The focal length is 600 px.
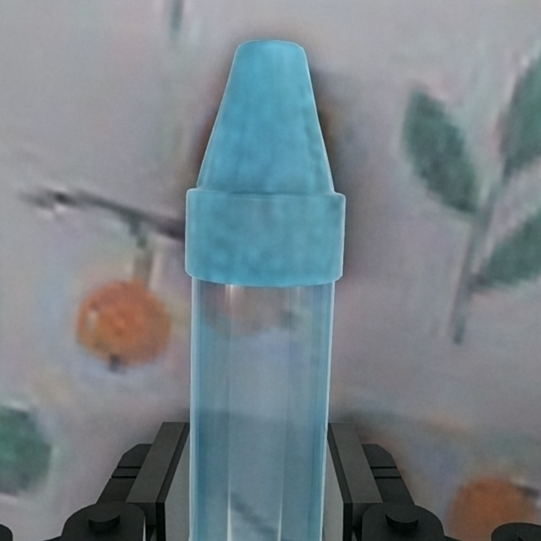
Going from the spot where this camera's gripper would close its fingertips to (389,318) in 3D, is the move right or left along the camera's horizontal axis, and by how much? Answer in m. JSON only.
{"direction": "right", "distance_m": 0.030}

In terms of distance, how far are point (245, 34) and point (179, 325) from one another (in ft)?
0.219

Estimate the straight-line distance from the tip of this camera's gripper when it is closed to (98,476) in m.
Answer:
0.042

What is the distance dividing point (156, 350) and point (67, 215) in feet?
0.121

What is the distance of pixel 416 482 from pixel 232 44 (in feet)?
0.365

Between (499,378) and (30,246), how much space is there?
0.374ft

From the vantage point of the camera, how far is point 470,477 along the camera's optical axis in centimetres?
14.8

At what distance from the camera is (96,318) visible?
0.141 metres

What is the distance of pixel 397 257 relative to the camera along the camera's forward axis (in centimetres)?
13.9

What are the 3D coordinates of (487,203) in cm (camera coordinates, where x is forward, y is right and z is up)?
(13.7, 4.9, 1.5)

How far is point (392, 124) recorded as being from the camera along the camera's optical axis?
135 mm

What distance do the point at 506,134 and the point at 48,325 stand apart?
0.113 metres

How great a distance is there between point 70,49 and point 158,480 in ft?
0.302

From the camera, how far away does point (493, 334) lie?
0.142m

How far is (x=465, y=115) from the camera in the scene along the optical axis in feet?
0.441

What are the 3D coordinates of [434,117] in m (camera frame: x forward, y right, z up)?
(0.134, 0.037, 0.034)

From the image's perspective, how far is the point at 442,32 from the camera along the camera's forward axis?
13.2cm

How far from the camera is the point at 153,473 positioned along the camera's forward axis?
0.360 ft

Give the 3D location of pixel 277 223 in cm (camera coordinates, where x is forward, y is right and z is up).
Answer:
(10.5, 0.1, 0.8)

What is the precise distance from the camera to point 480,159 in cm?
13.6

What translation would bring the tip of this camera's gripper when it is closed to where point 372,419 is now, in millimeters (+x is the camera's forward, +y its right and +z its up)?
(14, 27, 9)
